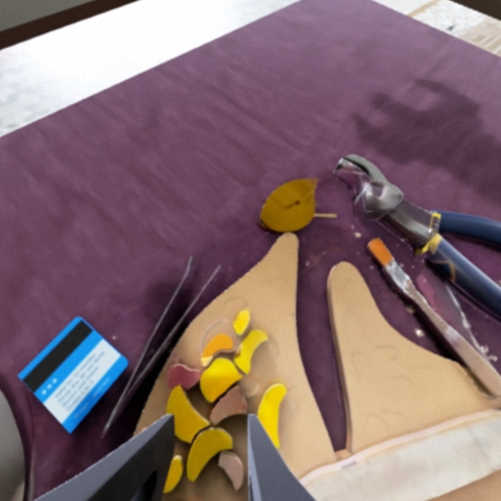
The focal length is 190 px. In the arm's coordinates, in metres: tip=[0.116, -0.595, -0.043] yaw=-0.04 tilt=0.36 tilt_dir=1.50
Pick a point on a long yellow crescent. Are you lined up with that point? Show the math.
Long yellow crescent: at (185, 409)
Spot straight below the gripper: (222, 393)
Offset right in the image ~ -0.022 m
Offset up in the image ~ -0.007 m
Image right, in the arm's axes = (cos(yaw), sin(yaw)) = (cos(-0.04), sin(-0.04)) = (0.999, -0.040)
Image up, in the arm's axes = (-sin(yaw), cos(yaw)) = (0.040, 0.999)
Move = offset right * image right + offset up * image up = -0.022 * (0.999, -0.040) + (-0.007) * (0.040, 0.999) = (-0.022, -0.006) m
Goal = tip + move = (0.116, -0.595) + (-0.022, -0.006) = (0.094, -0.601) m
Distance to move = sqrt((-0.022)**2 + (-0.006)**2) = 0.023 m
Lined up (within 0.02 m)? 0.023 >= 0.02, so no
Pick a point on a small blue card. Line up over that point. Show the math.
Small blue card: at (63, 364)
Spot straight below the gripper: (222, 393)
Offset right in the image ~ -0.108 m
Offset up in the image ~ 0.016 m
Image right, in the arm's axes = (cos(yaw), sin(yaw)) = (cos(-0.04), sin(-0.04)) = (0.999, -0.040)
Image up, in the arm's axes = (-sin(yaw), cos(yaw)) = (0.040, 0.999)
Move = offset right * image right + offset up * image up = -0.108 * (0.999, -0.040) + 0.016 * (0.040, 0.999) = (-0.107, 0.020) m
Goal = tip + move = (0.116, -0.595) + (-0.107, 0.020) = (0.009, -0.575) m
Distance to move = sqrt((-0.107)**2 + 0.020**2) = 0.109 m
Lined up before moving (within 0.02 m)? 0.109 >= 0.02, so no
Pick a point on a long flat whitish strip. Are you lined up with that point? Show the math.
Long flat whitish strip: at (409, 456)
Spot straight below the gripper: (222, 393)
Offset right in the image ~ 0.108 m
Offset up in the image ~ -0.030 m
Image right, in the arm's axes = (cos(yaw), sin(yaw)) = (cos(-0.04), sin(-0.04)) = (0.999, -0.040)
Image up, in the arm's axes = (-sin(yaw), cos(yaw)) = (0.040, 0.999)
Move = offset right * image right + offset up * image up = 0.108 * (0.999, -0.040) + (-0.030) * (0.040, 0.999) = (0.107, -0.034) m
Goal = tip + move = (0.116, -0.595) + (0.107, -0.034) = (0.223, -0.629) m
Distance to move = sqrt(0.107**2 + (-0.034)**2) = 0.112 m
Lined up (within 0.02 m)? 0.112 >= 0.02, so no
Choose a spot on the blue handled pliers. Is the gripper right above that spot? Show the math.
Blue handled pliers: at (418, 222)
Spot straight below the gripper: (222, 393)
Offset right in the image ~ 0.159 m
Offset up in the image ~ 0.125 m
Image right, in the arm's axes = (cos(yaw), sin(yaw)) = (cos(-0.04), sin(-0.04)) = (0.999, -0.040)
Image up, in the arm's axes = (-sin(yaw), cos(yaw)) = (0.040, 0.999)
Move = offset right * image right + offset up * image up = 0.159 * (0.999, -0.040) + 0.125 * (0.040, 0.999) = (0.164, 0.119) m
Goal = tip + move = (0.116, -0.595) + (0.164, 0.119) = (0.280, -0.476) m
Distance to move = sqrt(0.164**2 + 0.119**2) = 0.203 m
Lined up (within 0.02 m)? 0.203 >= 0.02, so no
